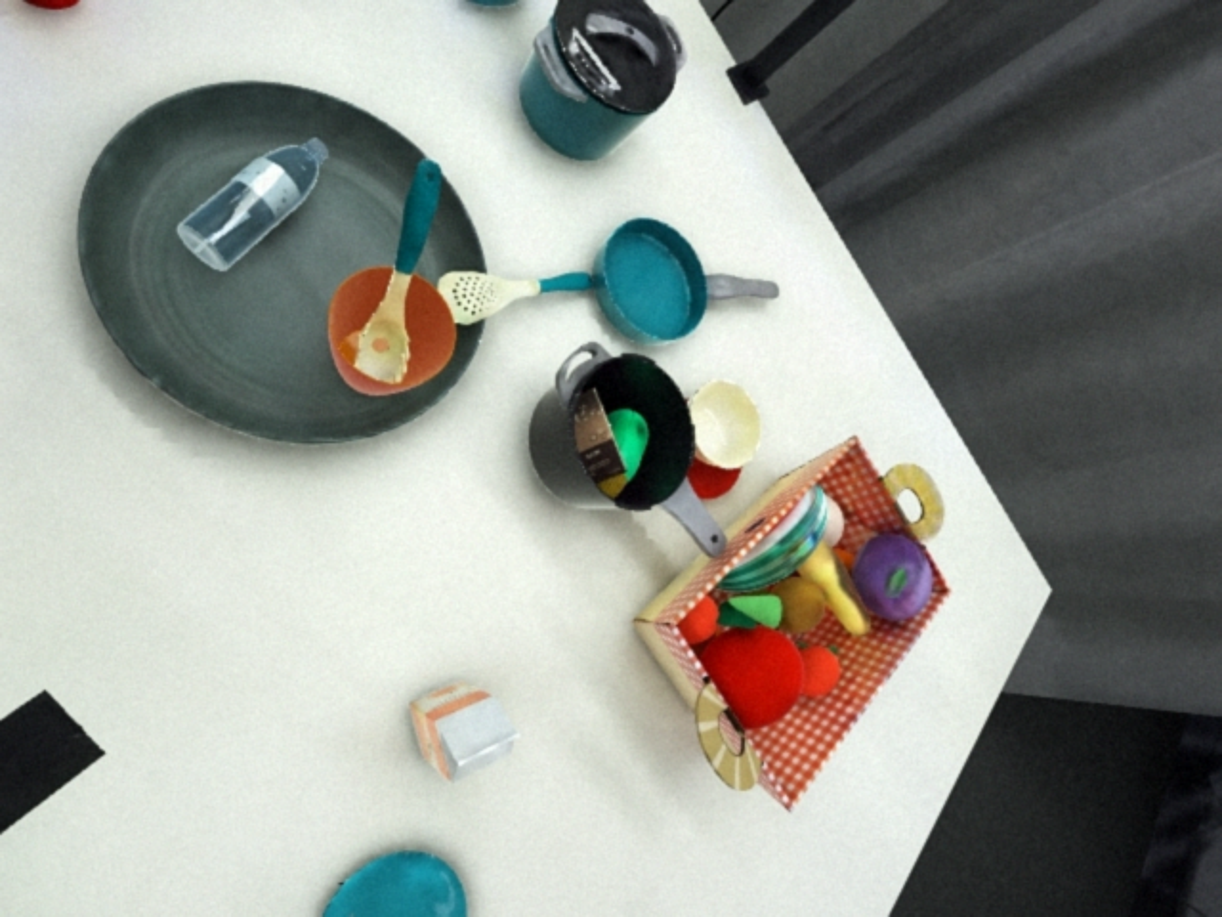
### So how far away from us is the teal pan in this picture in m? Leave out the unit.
0.636

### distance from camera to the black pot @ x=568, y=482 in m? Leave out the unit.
0.508

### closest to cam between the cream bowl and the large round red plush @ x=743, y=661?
large round red plush

